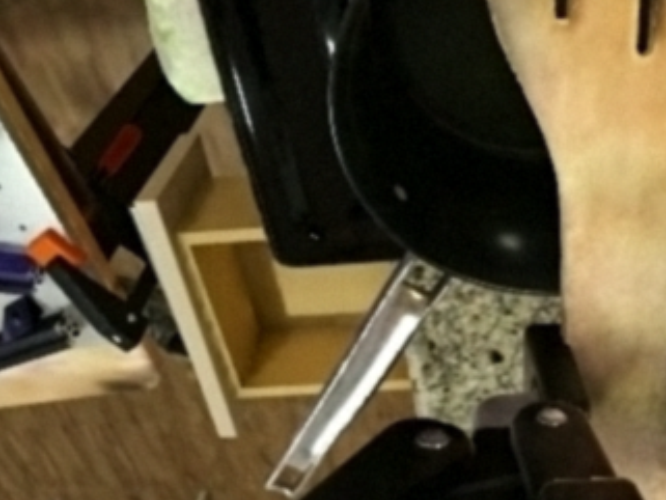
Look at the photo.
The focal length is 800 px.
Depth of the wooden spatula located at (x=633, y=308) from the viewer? I'd say 141 millimeters.
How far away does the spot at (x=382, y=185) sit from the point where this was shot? Approximately 333 millimeters.
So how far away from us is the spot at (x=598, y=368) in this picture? 146 millimeters.
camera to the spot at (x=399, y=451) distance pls The spot at (x=399, y=451) sits about 110 millimeters away.
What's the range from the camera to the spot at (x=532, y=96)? Roughly 133 millimeters from the viewpoint.
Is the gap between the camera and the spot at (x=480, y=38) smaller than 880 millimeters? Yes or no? yes
